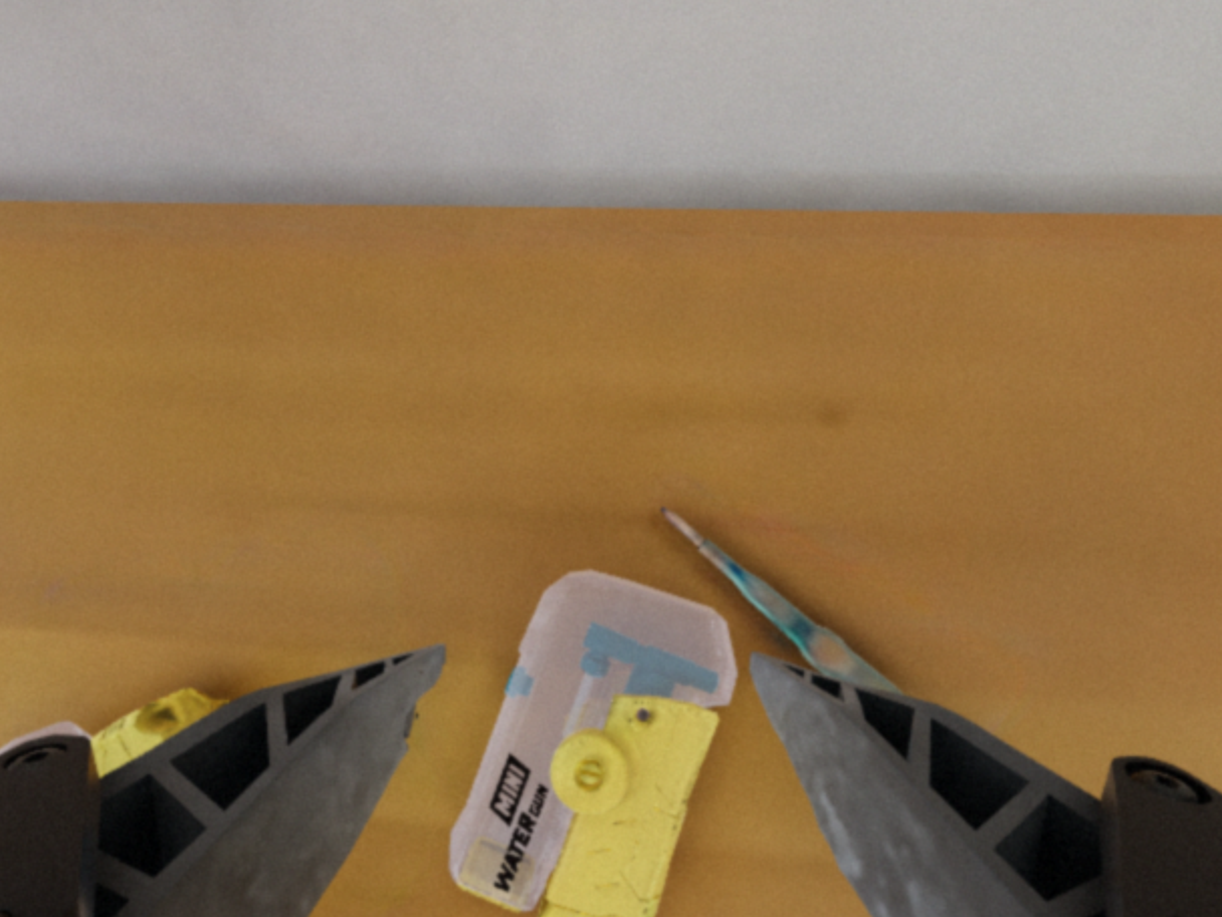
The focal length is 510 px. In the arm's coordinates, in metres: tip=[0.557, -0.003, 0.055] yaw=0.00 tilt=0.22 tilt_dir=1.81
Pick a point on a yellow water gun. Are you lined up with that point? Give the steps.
Yellow water gun: at (601, 823)
Going straight down, the gripper lands at: (602, 632)
Offset right in the picture ≈ 0.001 m
Offset up in the picture ≈ -0.050 m
Picture right, in the arm's axes = (cos(yaw), sin(yaw)) = (cos(0.00), sin(0.00)) = (1.000, 0.000)
Picture up, in the arm's axes = (-sin(yaw), cos(yaw)) = (0.000, 1.000)
Move = offset right × picture right + offset up × picture up = 0.001 × (1.000, 0.000) + (-0.050) × (0.000, 1.000) = (0.001, -0.050) m
Goal = tip + move = (0.557, -0.003) + (0.001, -0.050) = (0.558, -0.053) m
Distance to move = √(0.001² + (-0.050)²) = 0.050 m
Lined up (within 0.02 m)? 0.050 ≥ 0.02, so no
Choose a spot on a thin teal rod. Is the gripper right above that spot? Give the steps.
Thin teal rod: at (804, 636)
Going straight down, the gripper lands at: (602, 632)
Offset right in the picture ≈ 0.058 m
Offset up in the picture ≈ -0.002 m
Picture right, in the arm's axes = (cos(yaw), sin(yaw)) = (cos(0.00), sin(0.00)) = (1.000, 0.000)
Picture up, in the arm's axes = (-sin(yaw), cos(yaw)) = (0.000, 1.000)
Move = offset right × picture right + offset up × picture up = 0.058 × (1.000, 0.000) + (-0.002) × (0.000, 1.000) = (0.058, -0.002) m
Goal = tip + move = (0.557, -0.003) + (0.058, -0.002) = (0.615, -0.005) m
Distance to move = √(0.058² + (-0.002)²) = 0.058 m
Lined up (within 0.02 m)? 0.058 ≥ 0.02, so no
